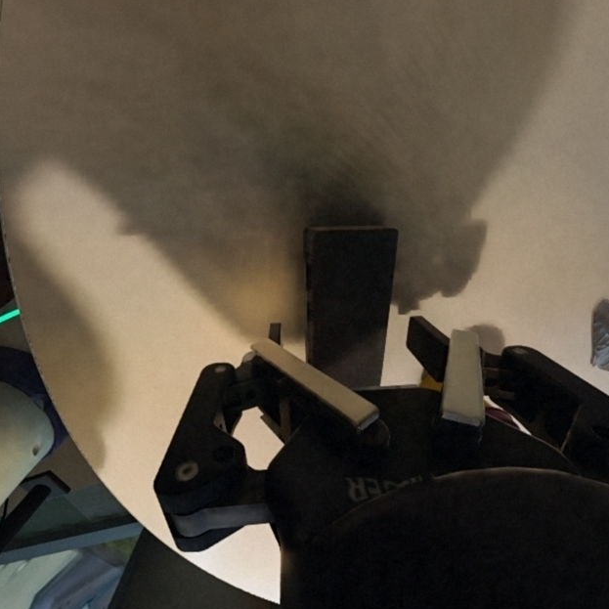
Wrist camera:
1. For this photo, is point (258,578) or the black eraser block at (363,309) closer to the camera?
The black eraser block at (363,309).
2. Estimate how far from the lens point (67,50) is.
13.3 cm.
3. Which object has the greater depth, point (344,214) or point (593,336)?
Point (593,336).
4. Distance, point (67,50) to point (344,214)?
15.8 cm.
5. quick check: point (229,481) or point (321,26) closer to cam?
Point (229,481).
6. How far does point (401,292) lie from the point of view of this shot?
18.9 cm.
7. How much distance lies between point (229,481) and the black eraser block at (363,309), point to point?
11.7 cm.
